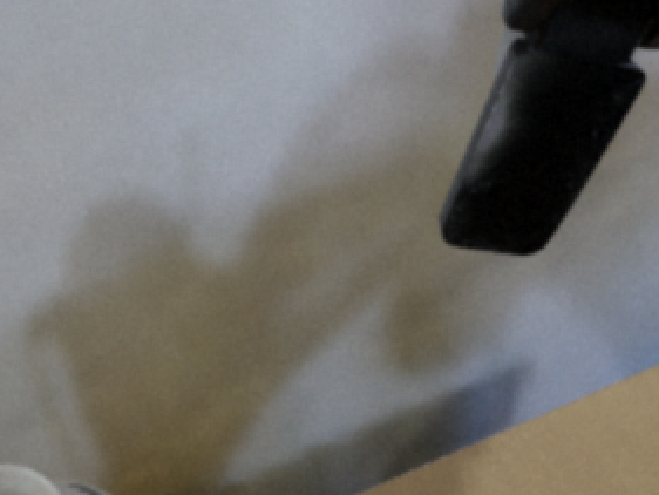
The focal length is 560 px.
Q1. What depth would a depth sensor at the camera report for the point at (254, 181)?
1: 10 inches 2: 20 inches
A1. 2

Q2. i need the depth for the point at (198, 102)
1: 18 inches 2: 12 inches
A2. 1

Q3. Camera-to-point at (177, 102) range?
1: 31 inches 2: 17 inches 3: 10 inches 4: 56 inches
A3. 2

